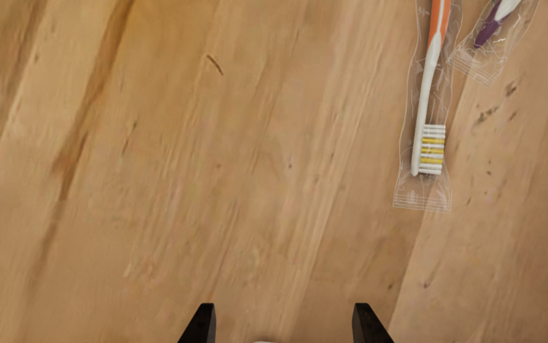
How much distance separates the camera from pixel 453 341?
221mm

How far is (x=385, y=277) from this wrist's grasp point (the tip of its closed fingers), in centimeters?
11.8

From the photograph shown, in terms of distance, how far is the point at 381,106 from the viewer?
0.751 feet

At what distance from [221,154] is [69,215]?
91mm

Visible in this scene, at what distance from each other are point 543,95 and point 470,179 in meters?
0.06

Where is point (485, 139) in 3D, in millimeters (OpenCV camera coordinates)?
(114, -17, 226)

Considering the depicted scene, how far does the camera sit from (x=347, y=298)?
0.22 metres

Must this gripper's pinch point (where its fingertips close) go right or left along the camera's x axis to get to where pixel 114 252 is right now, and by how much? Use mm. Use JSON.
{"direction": "left", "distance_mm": 91}

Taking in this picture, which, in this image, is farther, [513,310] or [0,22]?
[0,22]

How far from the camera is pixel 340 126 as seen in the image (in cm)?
22.9

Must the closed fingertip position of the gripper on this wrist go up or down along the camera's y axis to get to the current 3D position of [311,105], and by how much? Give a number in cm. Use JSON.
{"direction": "up", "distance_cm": 7.7}

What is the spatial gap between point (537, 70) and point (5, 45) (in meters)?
0.30

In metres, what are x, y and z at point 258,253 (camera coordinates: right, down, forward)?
(-0.009, 0.045, 0.227)

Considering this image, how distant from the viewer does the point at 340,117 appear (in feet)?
0.75

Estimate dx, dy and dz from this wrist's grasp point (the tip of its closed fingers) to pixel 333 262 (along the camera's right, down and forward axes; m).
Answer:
(0.029, 0.008, 0.104)

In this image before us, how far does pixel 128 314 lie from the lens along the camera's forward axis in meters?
0.23

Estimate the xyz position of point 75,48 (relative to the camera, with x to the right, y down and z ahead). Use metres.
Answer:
(-0.113, -0.070, 0.238)

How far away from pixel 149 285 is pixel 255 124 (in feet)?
0.35

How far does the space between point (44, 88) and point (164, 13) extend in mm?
80

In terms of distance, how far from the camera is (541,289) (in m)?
0.22

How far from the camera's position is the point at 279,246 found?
0.745ft

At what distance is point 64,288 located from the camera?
0.23 metres

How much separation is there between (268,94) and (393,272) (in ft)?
0.39
